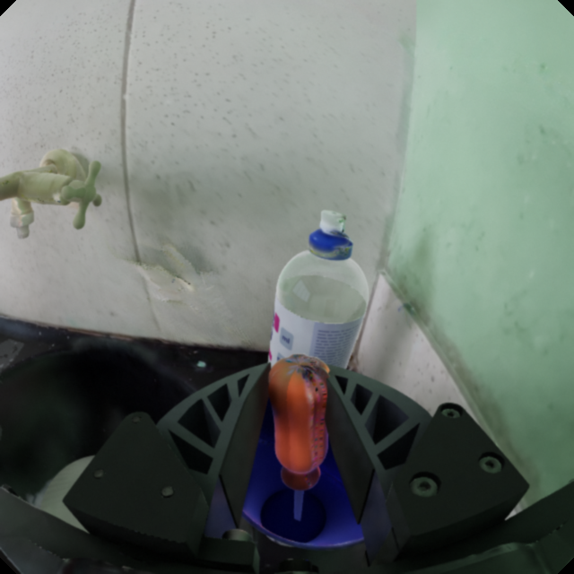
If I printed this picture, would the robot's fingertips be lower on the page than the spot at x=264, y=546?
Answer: No
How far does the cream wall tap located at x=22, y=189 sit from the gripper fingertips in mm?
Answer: ~279 mm
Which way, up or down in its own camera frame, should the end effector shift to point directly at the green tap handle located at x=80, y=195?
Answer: Up
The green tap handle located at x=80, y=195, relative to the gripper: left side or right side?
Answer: Left
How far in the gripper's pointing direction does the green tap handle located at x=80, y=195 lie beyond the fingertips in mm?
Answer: ~69 mm
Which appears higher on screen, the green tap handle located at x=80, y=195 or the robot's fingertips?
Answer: The green tap handle located at x=80, y=195
